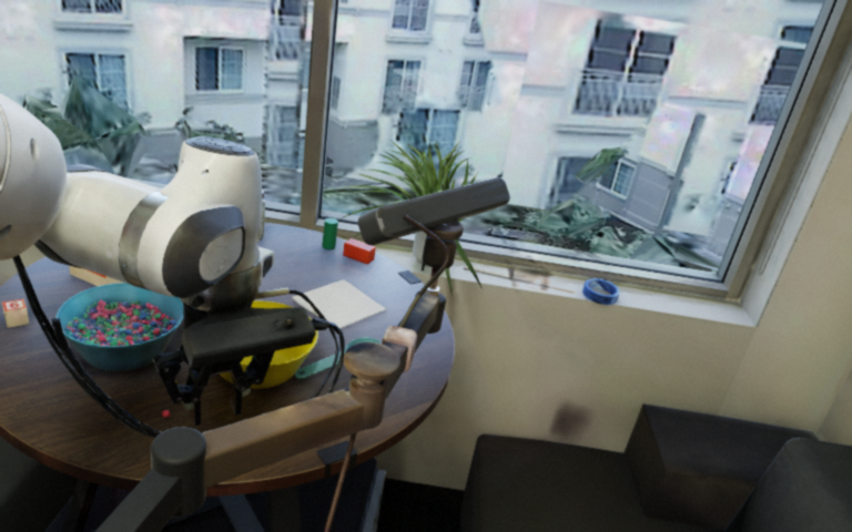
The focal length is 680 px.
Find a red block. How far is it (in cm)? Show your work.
Position in the image: (368, 252)
Opposite edges: (344, 245), (374, 256)
Size in pixels = sqrt((374 - 344)^2 + (256 - 245)^2) = 32 px
Real size ≈ 6.7 cm
Distance = focal length * real size / size in pixels = 680 * 6.7 / 32 = 142.4 cm
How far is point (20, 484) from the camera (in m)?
1.586
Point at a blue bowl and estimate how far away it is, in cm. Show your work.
Position in the image: (172, 305)
Opposite edges: (57, 310), (169, 341)
Size in pixels = sqrt((169 - 57)^2 + (341 - 310)^2) = 116 px
Real size ≈ 16.8 cm
Distance = focal length * real size / size in pixels = 680 * 16.8 / 116 = 98.5 cm
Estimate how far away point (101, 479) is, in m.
0.826
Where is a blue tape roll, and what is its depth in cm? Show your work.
Position in the image: (615, 294)
Opposite edges: (583, 285), (617, 297)
Size in pixels = sqrt((617 - 583)^2 + (297 - 285)^2) = 36 px
Real size ≈ 9.4 cm
Distance = focal length * real size / size in pixels = 680 * 9.4 / 36 = 177.6 cm
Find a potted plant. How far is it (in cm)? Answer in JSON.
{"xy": [429, 183], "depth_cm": 171.7}
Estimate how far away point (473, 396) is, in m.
2.004
